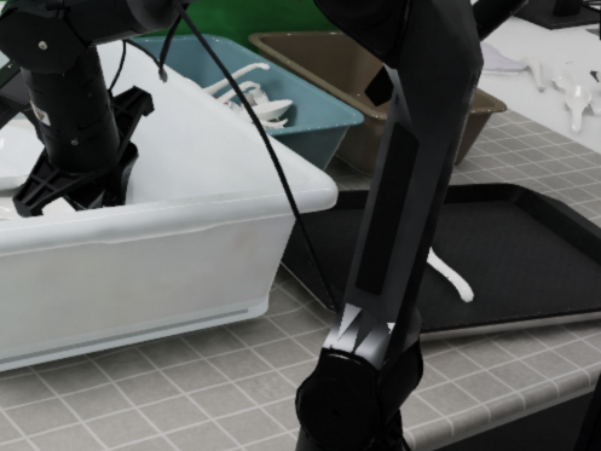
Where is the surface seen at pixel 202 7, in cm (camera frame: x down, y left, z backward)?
(-27.7, 12.5, -158.2)

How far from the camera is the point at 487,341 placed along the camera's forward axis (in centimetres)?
118.9

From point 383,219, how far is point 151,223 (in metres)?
0.240

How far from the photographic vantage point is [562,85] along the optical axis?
2011mm

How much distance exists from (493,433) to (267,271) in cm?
143.6

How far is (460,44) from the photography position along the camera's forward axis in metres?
0.737

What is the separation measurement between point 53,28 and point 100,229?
0.166m

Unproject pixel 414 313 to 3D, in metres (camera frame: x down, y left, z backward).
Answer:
(0.060, -0.077, -0.837)

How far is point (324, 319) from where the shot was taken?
1.164 metres

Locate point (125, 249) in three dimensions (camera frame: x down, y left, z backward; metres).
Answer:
(0.020, 0.141, -0.992)

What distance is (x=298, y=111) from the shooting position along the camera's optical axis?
1.491m

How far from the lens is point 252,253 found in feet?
3.573

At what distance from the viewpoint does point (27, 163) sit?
1243 mm

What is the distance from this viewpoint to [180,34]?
1578 millimetres

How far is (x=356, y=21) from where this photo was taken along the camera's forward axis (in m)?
0.725
